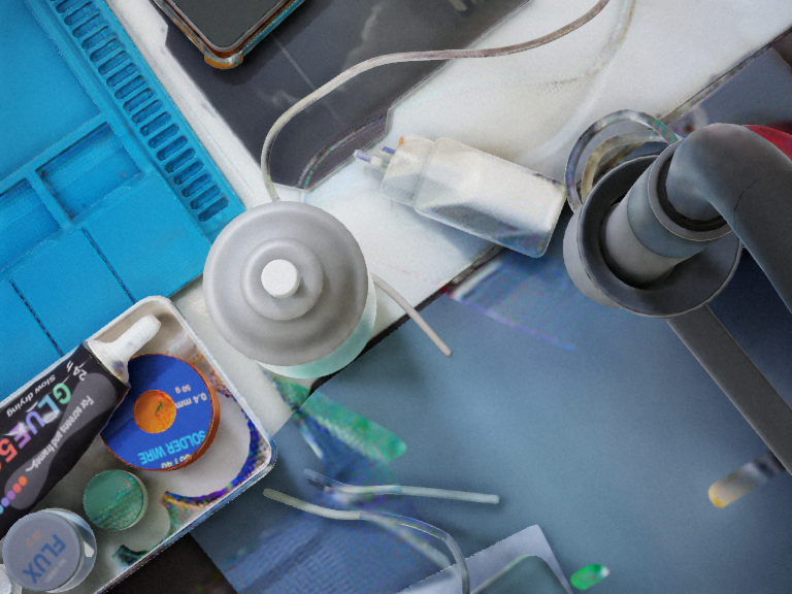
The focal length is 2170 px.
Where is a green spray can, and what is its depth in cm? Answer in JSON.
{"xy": [315, 287], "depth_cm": 85.1}
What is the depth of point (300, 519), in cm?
102.2
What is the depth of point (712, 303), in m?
1.01
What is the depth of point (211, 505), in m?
1.02
